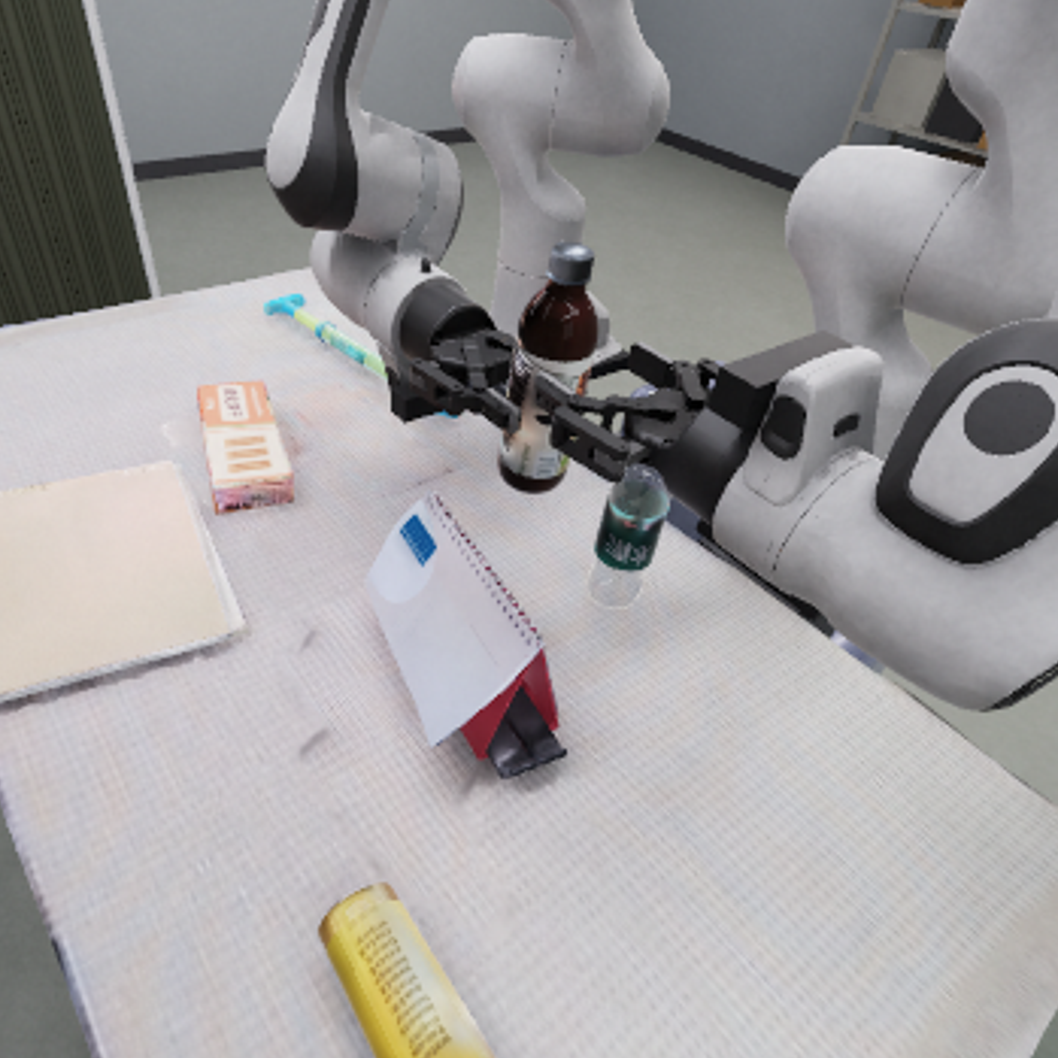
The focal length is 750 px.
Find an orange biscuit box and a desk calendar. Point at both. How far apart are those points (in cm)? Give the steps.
Orange biscuit box: at (262, 468), depth: about 84.4 cm
Desk calendar: at (459, 601), depth: about 61.7 cm
Difference across the image: about 27.1 cm
Depth difference = 84.4 - 61.7 = 22.7 cm
Total distance = sqrt(difference across the image^2 + depth difference^2) = sqrt(27.1^2 + 22.7^2) = 35.4 cm
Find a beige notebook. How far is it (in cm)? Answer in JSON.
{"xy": [40, 586], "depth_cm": 71.5}
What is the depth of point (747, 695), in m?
0.703
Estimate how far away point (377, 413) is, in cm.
100.4
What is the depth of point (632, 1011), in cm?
50.2
